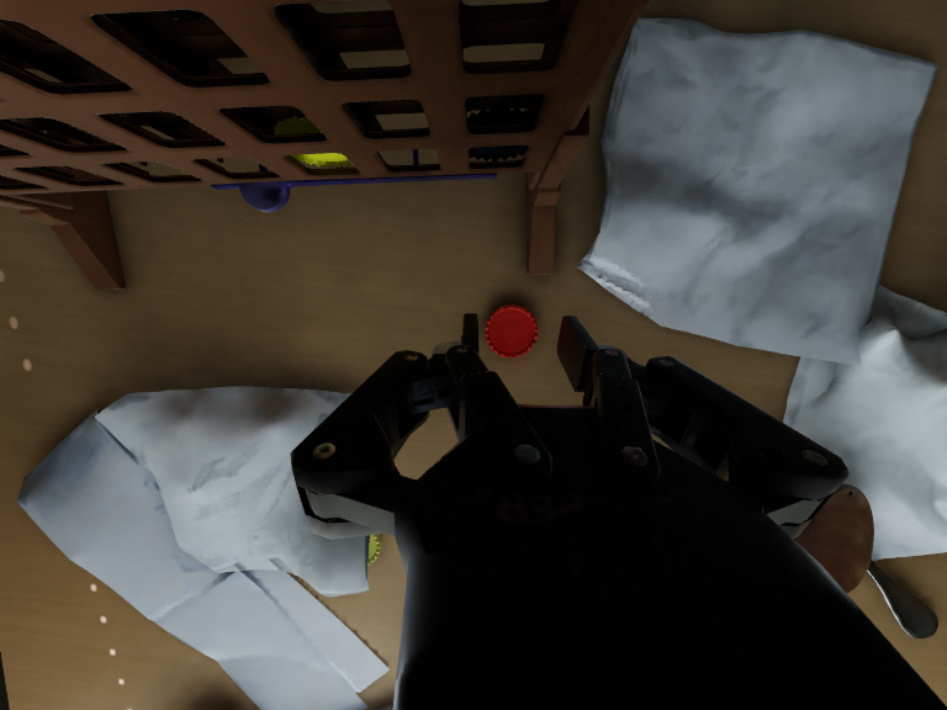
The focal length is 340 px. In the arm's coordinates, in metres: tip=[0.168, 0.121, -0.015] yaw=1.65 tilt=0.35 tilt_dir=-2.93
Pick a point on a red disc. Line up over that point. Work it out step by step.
Red disc: at (516, 333)
Where the gripper would land: (511, 325)
Offset right in the image ~ 0.004 m
Offset up in the image ~ -0.004 m
Image right, in the arm's axes = (cos(yaw), sin(yaw)) = (cos(1.65), sin(1.65)) = (-0.079, 0.997)
Image up, in the arm's axes = (-sin(yaw), cos(yaw)) = (-0.997, -0.079)
Move = offset right * image right + offset up * image up = 0.004 * (-0.079, 0.997) + (-0.004) * (-0.997, -0.079) = (0.004, 0.004) m
Goal = tip + move = (0.168, 0.121) + (0.004, 0.004) = (0.172, 0.125) m
Length of the move = sqrt(0.004**2 + 0.004**2) = 0.006 m
Lined up already (within 0.02 m)? 0.006 < 0.02, so yes
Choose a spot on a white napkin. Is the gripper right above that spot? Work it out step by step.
White napkin: at (809, 167)
Where the gripper would land: (511, 325)
Offset right in the image ~ 0.161 m
Offset up in the image ~ 0.095 m
Image right, in the arm's axes = (cos(yaw), sin(yaw)) = (cos(1.65), sin(1.65)) = (-0.079, 0.997)
Image up, in the arm's axes = (-sin(yaw), cos(yaw)) = (-0.997, -0.079)
Move = offset right * image right + offset up * image up = 0.161 * (-0.079, 0.997) + 0.095 * (-0.997, -0.079) = (-0.107, 0.153) m
Goal = tip + move = (0.168, 0.121) + (-0.107, 0.153) = (0.061, 0.274) m
Length of the move = sqrt((-0.107)**2 + 0.153**2) = 0.187 m
Lined up (within 0.02 m)? 0.187 >= 0.02, so no
